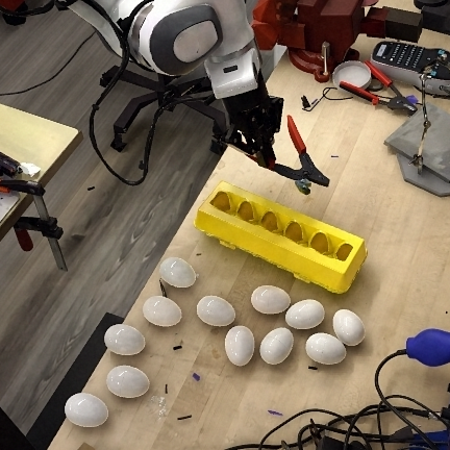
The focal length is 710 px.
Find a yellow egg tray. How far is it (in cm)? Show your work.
Position in the image: (307, 257)
Edges: (201, 205), (359, 270)
Span in pixels = sqrt((359 - 201)^2 + (270 - 205)^2) = 171 px
True span ≈ 28.7 cm
Distance from the camera = focal length * true span / span in pixels = 710 * 28.7 / 171 = 119.2 cm
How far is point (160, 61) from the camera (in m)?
0.952
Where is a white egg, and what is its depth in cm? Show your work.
Position in the image: (276, 342)
Edges: (263, 359), (290, 332)
Span in pixels = sqrt((290 - 263)^2 + (359 - 332)^2) = 38 px
True span ≈ 5.9 cm
Distance from the camera = focal length * true span / span in pixels = 710 * 5.9 / 38 = 110.2 cm
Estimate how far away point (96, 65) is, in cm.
290.2
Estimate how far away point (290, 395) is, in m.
1.066
